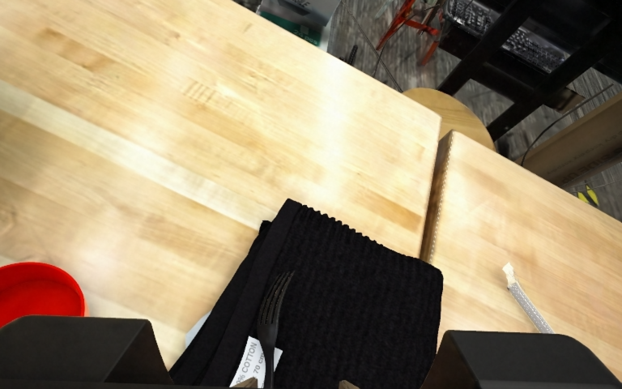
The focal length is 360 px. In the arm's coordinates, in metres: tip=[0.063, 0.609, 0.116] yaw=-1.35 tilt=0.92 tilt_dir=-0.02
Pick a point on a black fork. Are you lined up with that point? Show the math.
Black fork: pixel (270, 334)
Going straight down, the gripper lands at: (246, 387)
Offset right in the image: about 0.010 m
Offset up in the image: about 0.035 m
Image right, in the arm's axes = (cos(yaw), sin(yaw)) = (cos(-1.35), sin(-1.35)) = (0.219, -0.976)
Image up, in the arm's axes = (-sin(yaw), cos(yaw)) = (0.976, 0.219)
Move = offset right * image right + offset up * image up = 0.010 * (0.219, -0.976) + 0.035 * (0.976, 0.219) = (0.036, -0.002) m
New position = tip + move = (0.063, 0.609) + (0.036, -0.002) = (0.099, 0.607) m
Length of the move = sqrt(0.036^2 + (-0.002)^2) = 0.036 m
Lined up (within 0.02 m)? 0.036 >= 0.02, so no
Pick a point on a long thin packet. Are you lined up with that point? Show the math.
Long thin packet: pixel (517, 297)
Going straight down, the gripper lands at: (246, 387)
Offset right in the image: about 0.297 m
Offset up in the image: about 0.099 m
Image right, in the arm's axes = (cos(yaw), sin(yaw)) = (cos(-1.35), sin(-1.35)) = (0.219, -0.976)
Image up, in the arm's axes = (-sin(yaw), cos(yaw)) = (0.976, 0.219)
Move = offset right * image right + offset up * image up = 0.297 * (0.219, -0.976) + 0.099 * (0.976, 0.219) = (0.162, -0.268) m
New position = tip + move = (0.063, 0.609) + (0.162, -0.268) = (0.225, 0.341) m
Length of the move = sqrt(0.162^2 + (-0.268)^2) = 0.313 m
Lined up (within 0.02 m)? 0.313 >= 0.02, so no
